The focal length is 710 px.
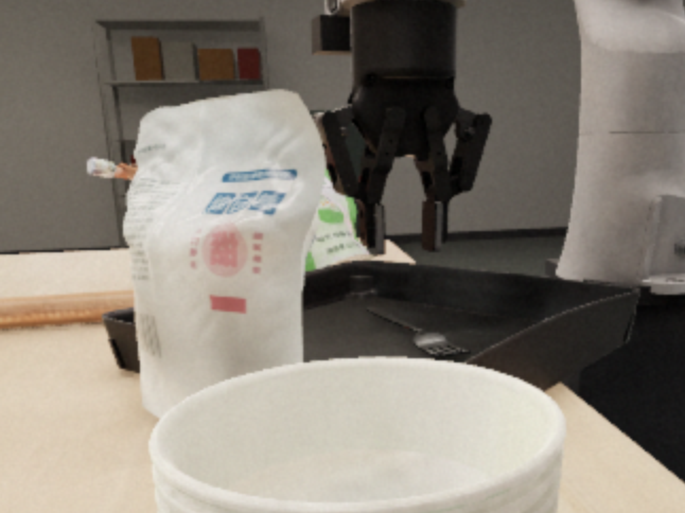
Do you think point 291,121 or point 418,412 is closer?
point 418,412

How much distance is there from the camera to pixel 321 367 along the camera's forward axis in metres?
0.165

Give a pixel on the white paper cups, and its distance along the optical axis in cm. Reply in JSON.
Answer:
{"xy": [440, 480], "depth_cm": 16.3}

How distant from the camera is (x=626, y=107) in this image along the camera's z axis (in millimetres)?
642

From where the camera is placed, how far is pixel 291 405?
0.537ft

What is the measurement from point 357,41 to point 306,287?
0.727 ft

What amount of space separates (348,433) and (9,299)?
531mm

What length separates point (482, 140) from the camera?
543mm

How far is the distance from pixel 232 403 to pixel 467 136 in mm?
429

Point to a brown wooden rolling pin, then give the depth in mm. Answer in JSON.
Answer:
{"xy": [9, 314], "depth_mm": 614}

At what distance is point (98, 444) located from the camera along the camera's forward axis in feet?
1.209

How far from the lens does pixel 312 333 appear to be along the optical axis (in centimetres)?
55.4

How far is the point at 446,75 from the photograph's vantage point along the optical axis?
19.99 inches

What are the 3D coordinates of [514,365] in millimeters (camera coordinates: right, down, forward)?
(94, 60, 374)

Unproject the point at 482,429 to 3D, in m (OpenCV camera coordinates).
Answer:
(0.032, 0.039, 0.153)

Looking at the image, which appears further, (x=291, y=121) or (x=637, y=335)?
(x=637, y=335)

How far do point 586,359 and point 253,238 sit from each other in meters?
0.249

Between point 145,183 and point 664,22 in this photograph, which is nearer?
point 145,183

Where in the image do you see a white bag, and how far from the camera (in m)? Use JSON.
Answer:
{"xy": [202, 291], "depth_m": 0.334}

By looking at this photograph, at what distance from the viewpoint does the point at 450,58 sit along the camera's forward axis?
506mm
